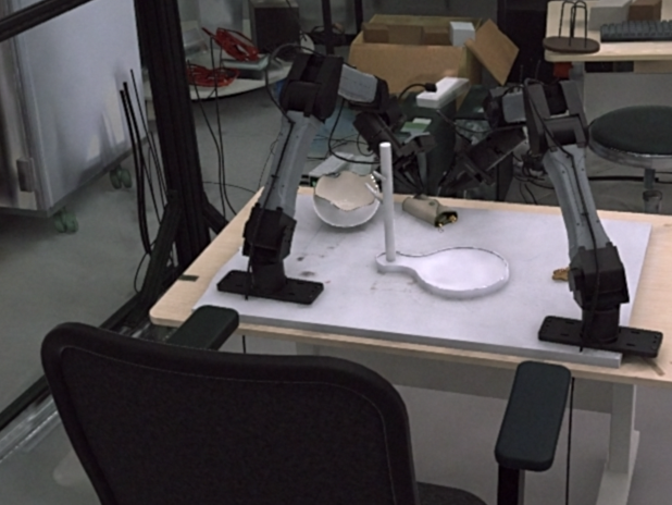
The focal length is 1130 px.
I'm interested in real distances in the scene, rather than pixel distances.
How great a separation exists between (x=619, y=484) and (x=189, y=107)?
5.337ft

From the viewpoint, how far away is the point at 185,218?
339.5 cm

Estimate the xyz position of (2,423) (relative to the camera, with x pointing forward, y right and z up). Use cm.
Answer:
(282.4, -83.0, -42.6)

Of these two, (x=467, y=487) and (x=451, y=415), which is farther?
(x=451, y=415)

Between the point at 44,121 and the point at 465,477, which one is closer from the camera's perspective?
the point at 465,477

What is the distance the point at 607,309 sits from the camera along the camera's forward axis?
73.47 inches

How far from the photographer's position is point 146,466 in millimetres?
1411

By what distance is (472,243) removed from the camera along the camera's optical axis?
2.26 meters

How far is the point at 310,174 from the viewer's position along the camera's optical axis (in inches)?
148.68

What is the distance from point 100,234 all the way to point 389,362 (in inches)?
64.32

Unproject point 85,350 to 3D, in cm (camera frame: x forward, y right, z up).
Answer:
(133.0, -29.4, -11.5)

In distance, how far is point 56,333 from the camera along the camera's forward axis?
1.32 meters

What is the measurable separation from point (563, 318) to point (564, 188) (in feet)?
0.75

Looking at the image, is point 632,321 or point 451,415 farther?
point 451,415

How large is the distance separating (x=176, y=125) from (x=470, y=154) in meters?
1.22

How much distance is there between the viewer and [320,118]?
7.023 feet

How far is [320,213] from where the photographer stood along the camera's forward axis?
2.33 m
